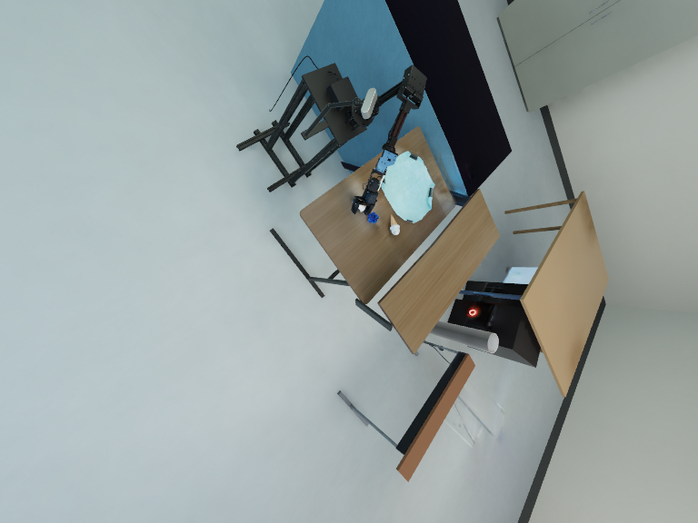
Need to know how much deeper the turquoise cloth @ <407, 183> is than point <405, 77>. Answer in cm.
42 centimeters
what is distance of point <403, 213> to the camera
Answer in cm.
117 centimeters
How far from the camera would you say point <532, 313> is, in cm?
184 centimeters
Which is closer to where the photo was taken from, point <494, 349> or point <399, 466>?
Point <399, 466>
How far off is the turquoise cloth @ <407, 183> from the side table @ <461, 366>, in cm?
121 centimeters
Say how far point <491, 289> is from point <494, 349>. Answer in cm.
73 centimeters
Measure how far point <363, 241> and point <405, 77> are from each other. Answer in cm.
57 centimeters
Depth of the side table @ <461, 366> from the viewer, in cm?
160 centimeters
